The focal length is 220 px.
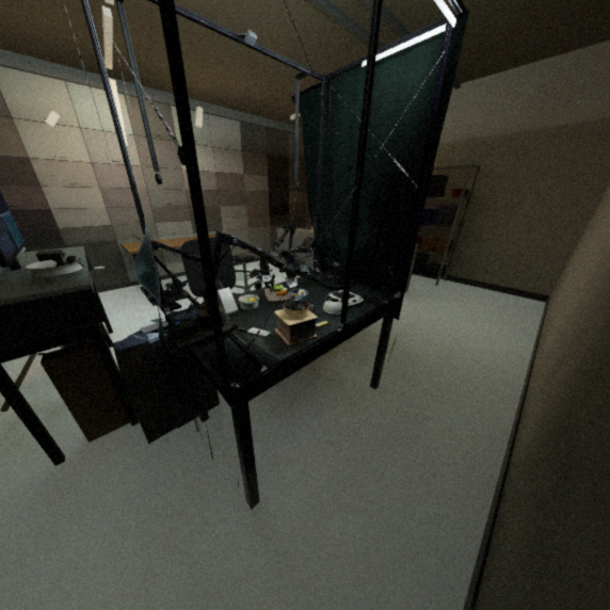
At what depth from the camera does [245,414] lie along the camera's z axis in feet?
2.671

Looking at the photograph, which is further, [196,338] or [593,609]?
[196,338]

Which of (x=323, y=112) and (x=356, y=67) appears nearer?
(x=356, y=67)

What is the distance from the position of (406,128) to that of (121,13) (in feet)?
4.334

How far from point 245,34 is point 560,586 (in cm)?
199.3

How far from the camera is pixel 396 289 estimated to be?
151.1cm

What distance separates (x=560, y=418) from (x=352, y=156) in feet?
5.301

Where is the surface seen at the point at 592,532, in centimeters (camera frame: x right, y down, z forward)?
(52.9, 42.4, 45.2)

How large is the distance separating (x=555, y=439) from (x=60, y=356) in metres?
2.123

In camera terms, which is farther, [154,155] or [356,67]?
[356,67]

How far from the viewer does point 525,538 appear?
27.31 inches

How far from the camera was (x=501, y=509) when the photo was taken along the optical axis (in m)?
1.018

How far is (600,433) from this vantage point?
0.578 metres

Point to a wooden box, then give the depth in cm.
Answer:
(300, 332), 99.5 cm

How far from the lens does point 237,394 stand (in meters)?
0.739

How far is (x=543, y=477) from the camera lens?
0.770 meters

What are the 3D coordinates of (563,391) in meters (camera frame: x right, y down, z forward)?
(1.028, 0.351, 0.966)

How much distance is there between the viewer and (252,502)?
3.439 feet
